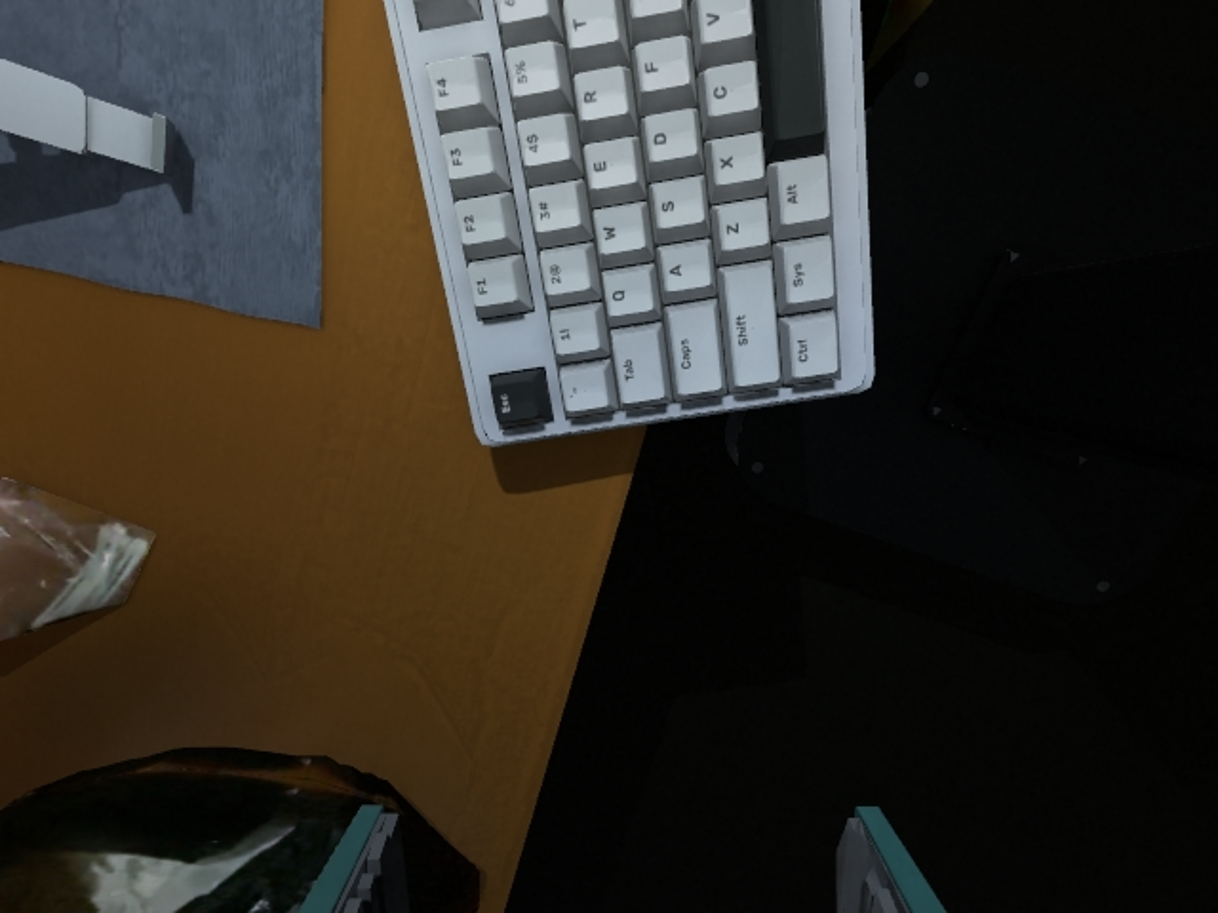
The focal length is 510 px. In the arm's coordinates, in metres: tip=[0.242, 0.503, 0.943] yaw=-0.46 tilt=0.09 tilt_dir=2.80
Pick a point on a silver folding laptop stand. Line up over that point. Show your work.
Silver folding laptop stand: pixel (23, 88)
Going straight down, the gripper lands at: (653, 388)
Gap right in the picture: about -0.213 m
Gap up in the picture: about 0.179 m
Picture right, in the arm's axes = (cos(yaw), sin(yaw)) = (cos(-0.46), sin(-0.46)) = (0.896, -0.444)
Picture up, in the arm's axes = (-sin(yaw), cos(yaw)) = (0.444, 0.896)
Move = gap right * picture right + gap up * picture up = -0.213 * (0.896, -0.444) + 0.179 * (0.444, 0.896) = (-0.111, 0.255) m
Target = tip + move = (0.242, 0.503) + (-0.111, 0.255) = (0.131, 0.758) m
Length of the move = sqrt((-0.111)^2 + 0.255^2) = 0.278 m
Already lined up (within 0.02 m)? 0.278 >= 0.02, so no
